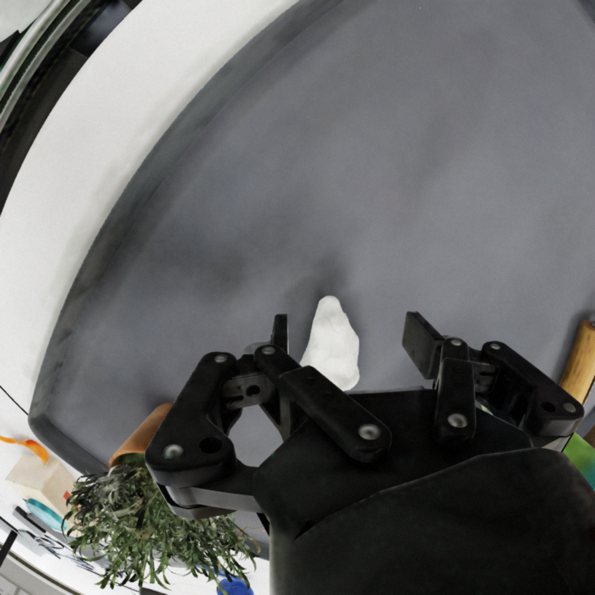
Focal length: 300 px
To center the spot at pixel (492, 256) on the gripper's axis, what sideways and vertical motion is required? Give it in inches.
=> Go 5.0 in to the right and 1.3 in up.
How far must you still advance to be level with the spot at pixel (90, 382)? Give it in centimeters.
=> About 4.0 cm.
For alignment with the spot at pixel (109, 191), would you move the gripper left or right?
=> My answer: left.
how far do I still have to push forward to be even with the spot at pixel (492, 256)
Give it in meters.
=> That'd be 0.043 m.
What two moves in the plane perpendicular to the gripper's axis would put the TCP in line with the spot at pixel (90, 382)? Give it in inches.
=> To center the spot at pixel (90, 382) on the tool axis, the gripper moves 8.6 in to the left and 3.2 in down.
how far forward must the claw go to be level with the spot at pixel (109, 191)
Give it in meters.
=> 0.045 m from the fingertips.
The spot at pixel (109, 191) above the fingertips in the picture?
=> Yes.
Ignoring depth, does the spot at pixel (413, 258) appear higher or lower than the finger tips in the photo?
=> In the photo, the spot at pixel (413, 258) appears higher than the finger tips.
